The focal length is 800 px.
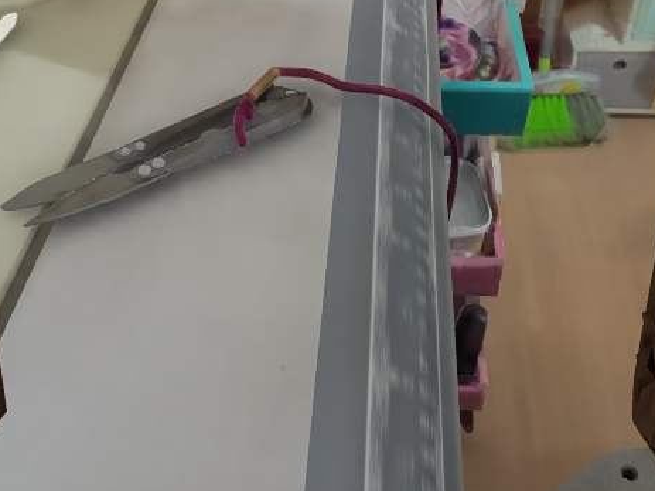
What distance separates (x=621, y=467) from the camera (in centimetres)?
57.5

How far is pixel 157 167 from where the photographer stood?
0.802ft

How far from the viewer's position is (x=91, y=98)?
0.923 feet

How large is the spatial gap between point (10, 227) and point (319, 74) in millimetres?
111

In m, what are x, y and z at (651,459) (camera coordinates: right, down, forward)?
(0.235, 0.155, 0.579)

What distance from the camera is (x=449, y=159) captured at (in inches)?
31.14

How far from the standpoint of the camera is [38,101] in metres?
0.280

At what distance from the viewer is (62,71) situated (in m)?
0.294

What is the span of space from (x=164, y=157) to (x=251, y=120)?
0.103 ft

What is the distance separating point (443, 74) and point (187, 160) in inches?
16.89

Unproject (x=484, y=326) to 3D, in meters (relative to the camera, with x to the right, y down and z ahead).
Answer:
(0.173, 0.089, 0.884)

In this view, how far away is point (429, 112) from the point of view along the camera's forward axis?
28.6cm

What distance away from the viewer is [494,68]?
71.8 cm
